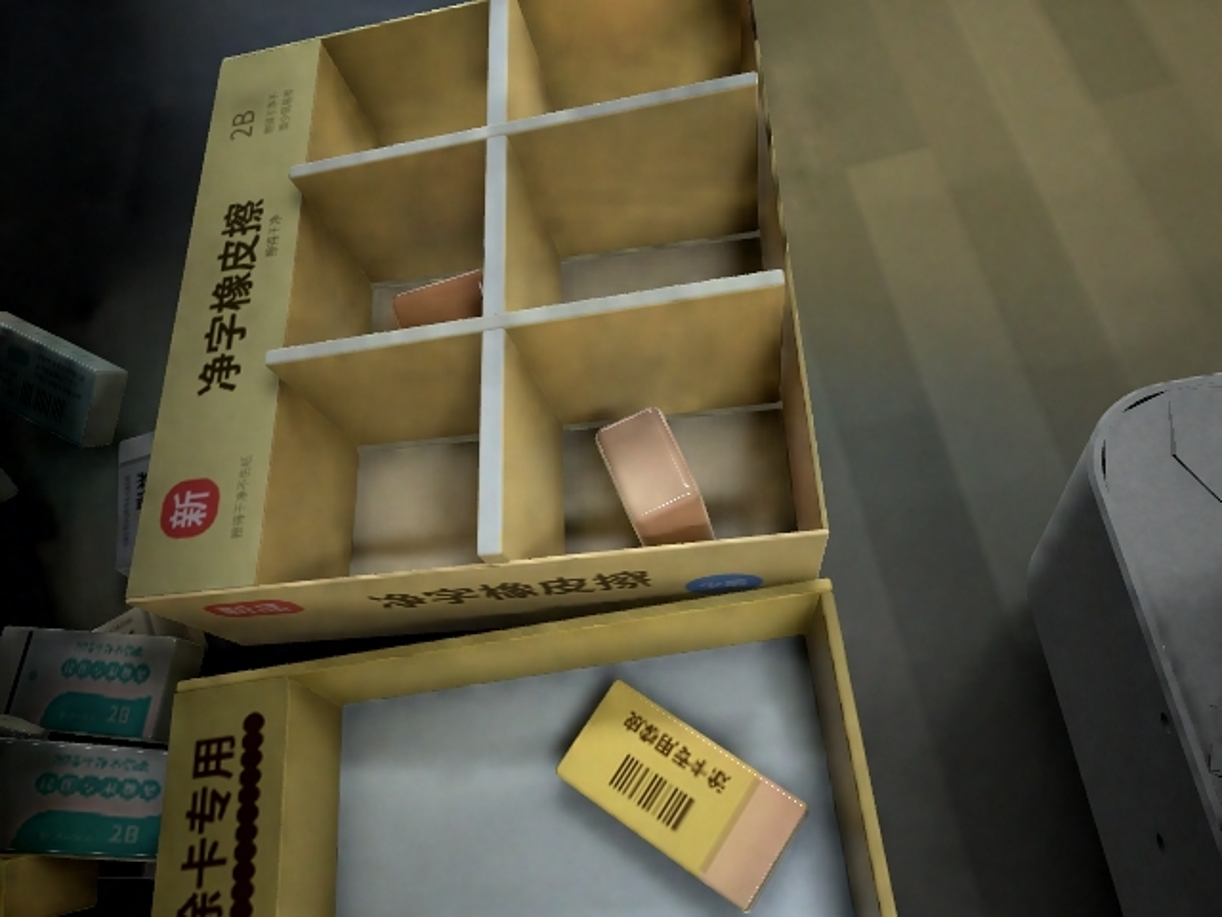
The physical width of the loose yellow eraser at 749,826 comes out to 0.026 metres.
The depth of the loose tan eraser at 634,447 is 0.215 metres.
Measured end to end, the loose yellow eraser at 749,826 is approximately 0.052 metres.
